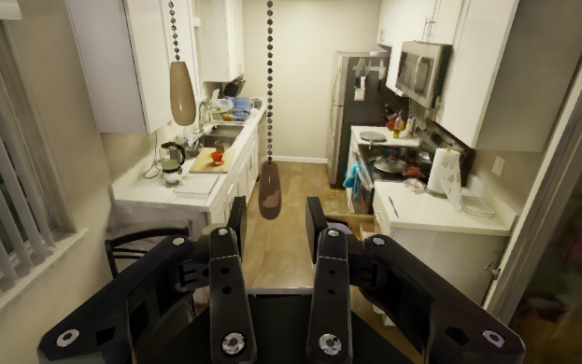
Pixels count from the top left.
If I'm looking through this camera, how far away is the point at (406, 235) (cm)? Close to 179.0 centimetres.
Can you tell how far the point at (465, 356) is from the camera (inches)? About 3.4 inches.
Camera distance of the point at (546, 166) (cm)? Depth: 108.1 centimetres.
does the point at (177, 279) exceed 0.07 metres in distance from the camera yes
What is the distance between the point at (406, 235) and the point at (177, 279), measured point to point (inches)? roughly 72.0 inches
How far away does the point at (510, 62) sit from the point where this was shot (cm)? About 127.5 centimetres from the camera.
